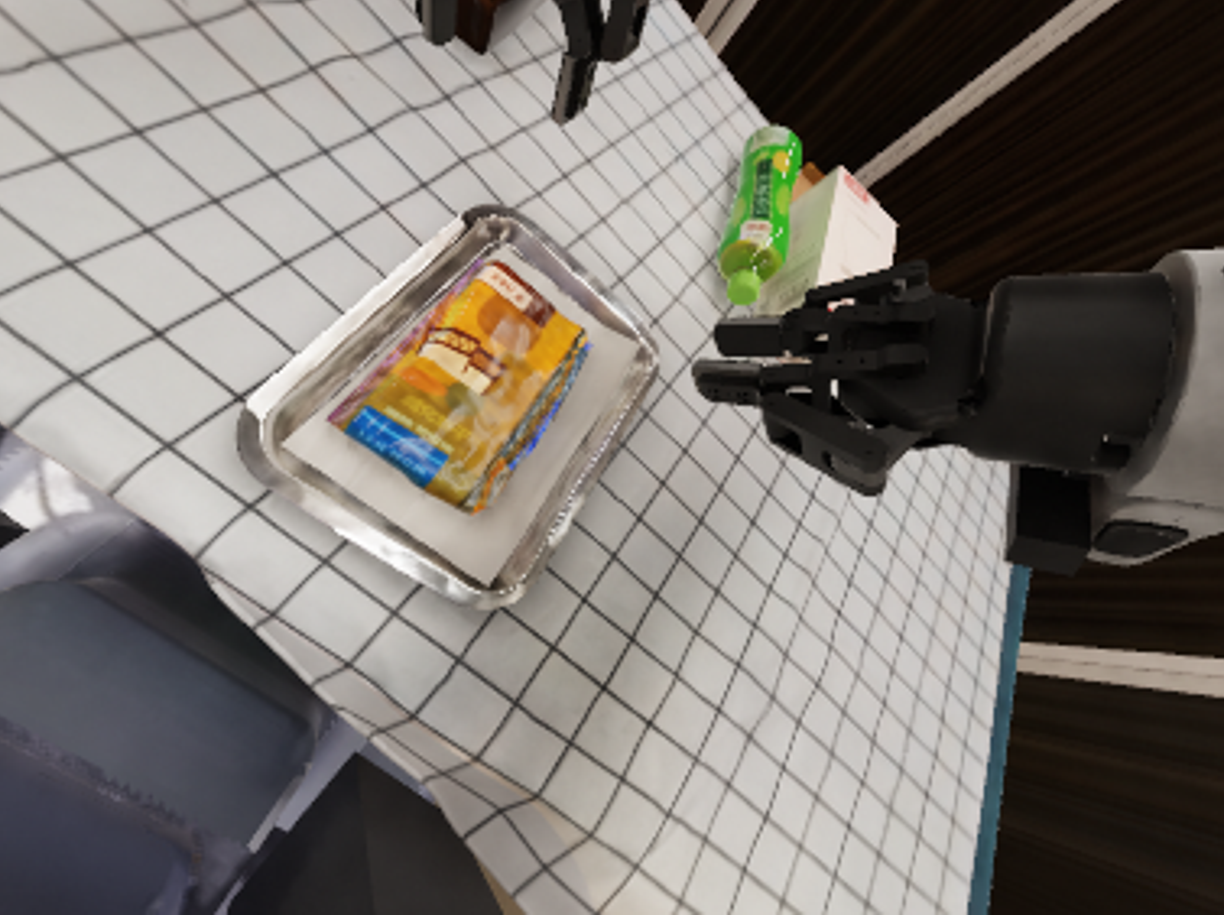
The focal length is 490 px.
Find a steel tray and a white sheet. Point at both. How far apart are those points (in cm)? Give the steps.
Steel tray: pixel (349, 352), depth ≈ 29.2 cm
White sheet: pixel (495, 540), depth ≈ 31.0 cm
Difference in the image plane ≈ 14.3 cm
Depth difference = 31.0 − 29.2 = 1.8 cm
Total distance = √(difference in the image plane² + depth difference²) = √(14.3² + 1.8²) = 14.4 cm
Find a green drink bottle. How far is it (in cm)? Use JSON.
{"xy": [767, 206], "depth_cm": 47.4}
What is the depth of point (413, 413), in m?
0.289
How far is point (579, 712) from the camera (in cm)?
32.8
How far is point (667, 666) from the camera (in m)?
0.370
